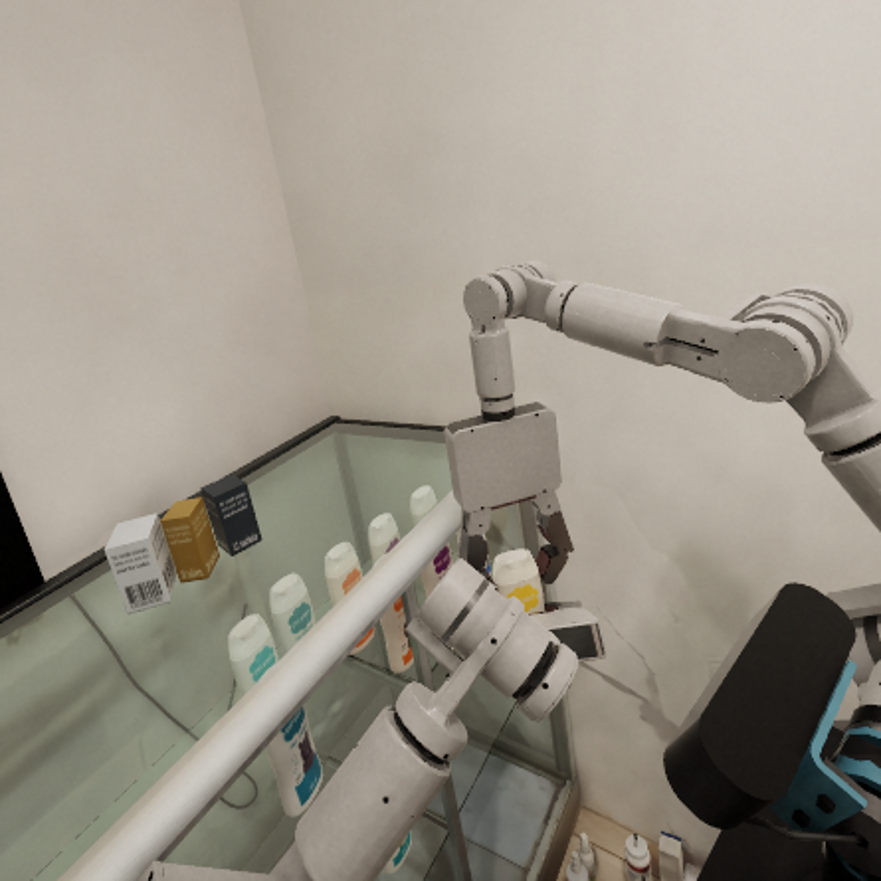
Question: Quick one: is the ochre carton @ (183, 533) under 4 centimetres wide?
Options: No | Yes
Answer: No

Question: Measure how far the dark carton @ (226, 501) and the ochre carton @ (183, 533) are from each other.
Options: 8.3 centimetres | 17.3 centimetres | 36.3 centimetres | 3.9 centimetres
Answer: 8.3 centimetres

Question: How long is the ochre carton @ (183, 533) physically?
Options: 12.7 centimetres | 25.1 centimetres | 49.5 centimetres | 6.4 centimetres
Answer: 12.7 centimetres

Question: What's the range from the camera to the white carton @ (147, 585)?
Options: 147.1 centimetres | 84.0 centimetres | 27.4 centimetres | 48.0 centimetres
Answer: 84.0 centimetres

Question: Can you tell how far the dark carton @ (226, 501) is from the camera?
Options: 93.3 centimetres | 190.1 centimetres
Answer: 93.3 centimetres

